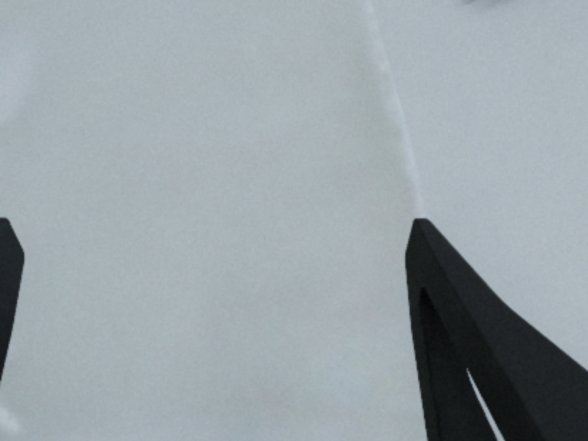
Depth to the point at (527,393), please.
Approximately 0.082 meters.
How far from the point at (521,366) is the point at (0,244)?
Approximately 0.104 meters.
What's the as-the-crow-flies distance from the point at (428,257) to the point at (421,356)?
Approximately 0.023 meters.
